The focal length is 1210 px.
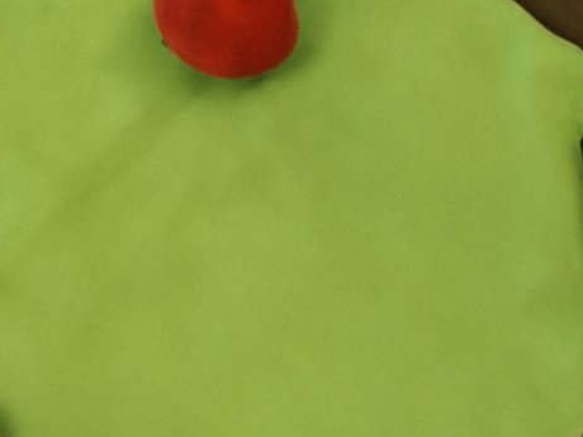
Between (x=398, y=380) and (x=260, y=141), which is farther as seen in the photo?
(x=260, y=141)

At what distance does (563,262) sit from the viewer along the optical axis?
350mm

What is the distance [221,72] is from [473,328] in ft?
0.339

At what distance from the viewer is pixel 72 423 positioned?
0.333m

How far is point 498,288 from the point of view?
1.147 feet

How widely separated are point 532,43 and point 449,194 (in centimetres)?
5.5

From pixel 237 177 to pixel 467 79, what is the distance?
0.077 m

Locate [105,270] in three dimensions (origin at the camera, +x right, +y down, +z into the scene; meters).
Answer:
(-0.054, 0.015, 0.347)

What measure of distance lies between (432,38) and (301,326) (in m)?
0.100

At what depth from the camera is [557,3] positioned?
1.255ft

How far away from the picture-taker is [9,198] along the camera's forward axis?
352 mm

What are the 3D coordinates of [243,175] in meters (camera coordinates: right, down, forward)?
(-0.014, -0.013, 0.358)

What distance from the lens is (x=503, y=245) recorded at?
0.354 m

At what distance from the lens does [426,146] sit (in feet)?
1.190

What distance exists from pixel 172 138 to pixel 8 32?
0.063m

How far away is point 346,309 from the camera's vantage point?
346 mm

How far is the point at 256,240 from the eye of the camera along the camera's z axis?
1.154ft

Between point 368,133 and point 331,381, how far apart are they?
0.250 feet

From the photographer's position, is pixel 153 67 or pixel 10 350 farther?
pixel 153 67

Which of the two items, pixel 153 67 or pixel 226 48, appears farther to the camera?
pixel 153 67

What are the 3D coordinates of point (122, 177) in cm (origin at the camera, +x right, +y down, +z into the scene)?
(-5.0, -1.2, 35.7)
